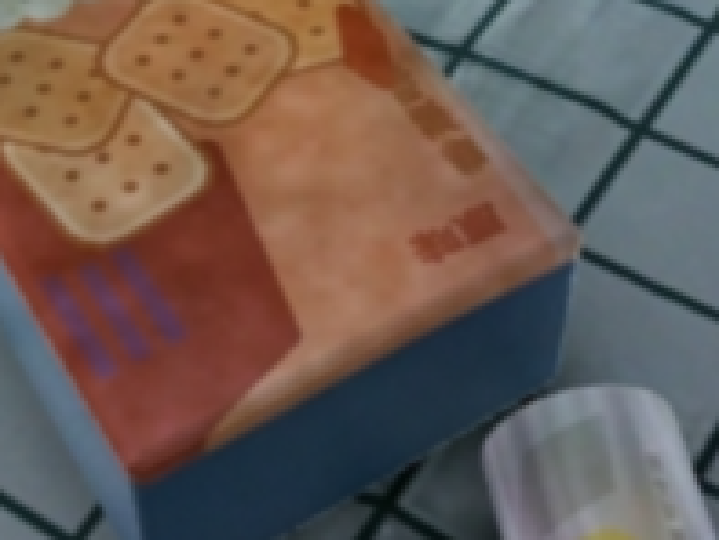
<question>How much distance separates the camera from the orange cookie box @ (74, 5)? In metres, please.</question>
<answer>0.348</answer>
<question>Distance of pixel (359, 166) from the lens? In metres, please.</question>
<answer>0.322</answer>
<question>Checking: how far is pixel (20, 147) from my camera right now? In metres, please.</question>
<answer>0.325</answer>
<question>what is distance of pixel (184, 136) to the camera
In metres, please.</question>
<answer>0.327</answer>
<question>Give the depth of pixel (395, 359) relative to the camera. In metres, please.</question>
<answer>0.308</answer>
